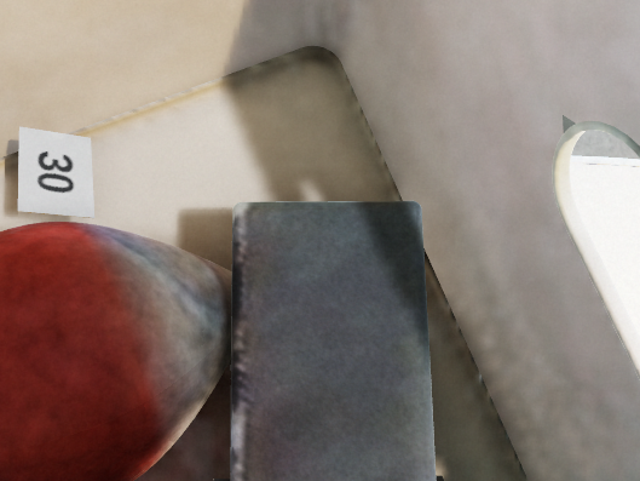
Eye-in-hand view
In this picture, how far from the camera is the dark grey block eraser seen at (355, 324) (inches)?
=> Looks like 6.6in.
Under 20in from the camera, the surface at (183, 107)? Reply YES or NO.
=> YES.
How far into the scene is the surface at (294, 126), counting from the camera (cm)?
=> Roughly 23.1cm from the viewpoint.
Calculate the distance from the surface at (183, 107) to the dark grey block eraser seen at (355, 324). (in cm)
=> Estimated: 10.7cm.
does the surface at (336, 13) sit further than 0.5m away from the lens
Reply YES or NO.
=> NO.
